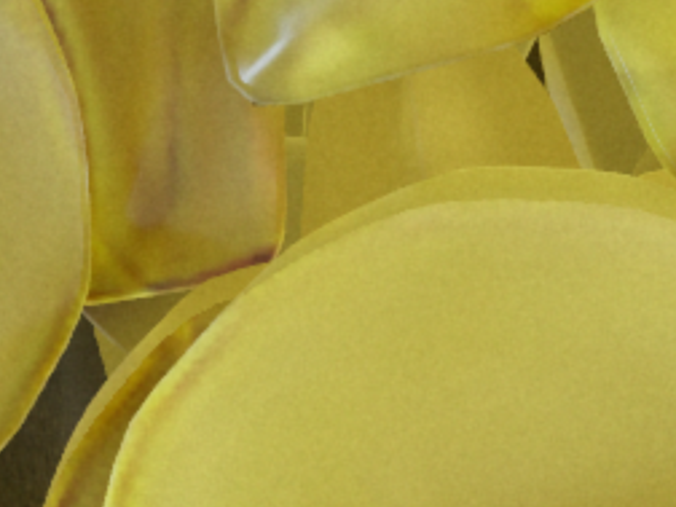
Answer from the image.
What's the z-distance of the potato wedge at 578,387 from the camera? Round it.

About 4in

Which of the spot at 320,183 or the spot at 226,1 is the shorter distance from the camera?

The spot at 226,1

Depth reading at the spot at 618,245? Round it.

About 4in

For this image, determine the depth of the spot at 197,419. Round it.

About 4in

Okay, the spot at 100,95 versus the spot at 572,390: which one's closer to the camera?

The spot at 572,390

